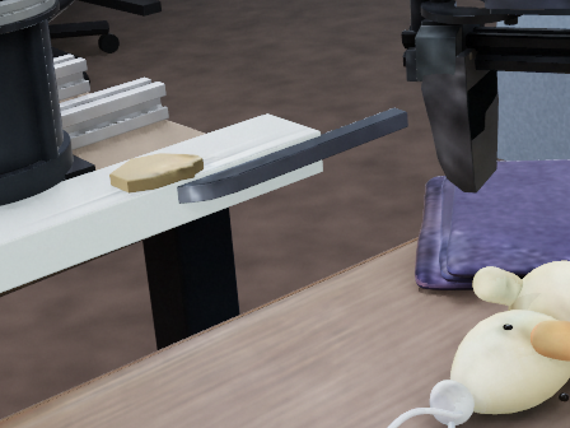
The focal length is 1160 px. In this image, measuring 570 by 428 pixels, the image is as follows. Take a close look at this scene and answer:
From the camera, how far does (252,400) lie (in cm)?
35.3

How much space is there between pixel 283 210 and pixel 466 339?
1.856 metres

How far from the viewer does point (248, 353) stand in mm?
379

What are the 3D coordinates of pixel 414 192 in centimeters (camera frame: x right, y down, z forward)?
(24.6, -4.0, 222.1)

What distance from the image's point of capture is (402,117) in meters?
0.549

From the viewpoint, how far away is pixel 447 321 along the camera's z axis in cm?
38.9

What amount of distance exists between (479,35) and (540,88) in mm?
282

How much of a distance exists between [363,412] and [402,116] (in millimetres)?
233

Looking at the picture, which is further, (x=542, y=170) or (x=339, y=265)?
(x=339, y=265)

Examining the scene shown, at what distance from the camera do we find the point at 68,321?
184.7cm

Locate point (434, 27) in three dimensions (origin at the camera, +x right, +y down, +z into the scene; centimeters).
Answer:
(4.4, -5.5, 34.5)

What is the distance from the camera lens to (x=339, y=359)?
1.219 ft

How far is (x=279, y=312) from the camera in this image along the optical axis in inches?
15.87

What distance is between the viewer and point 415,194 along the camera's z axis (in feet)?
7.268

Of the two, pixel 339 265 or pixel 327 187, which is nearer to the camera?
pixel 339 265

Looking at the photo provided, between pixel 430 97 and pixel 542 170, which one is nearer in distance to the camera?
pixel 430 97

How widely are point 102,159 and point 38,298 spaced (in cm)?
140.3
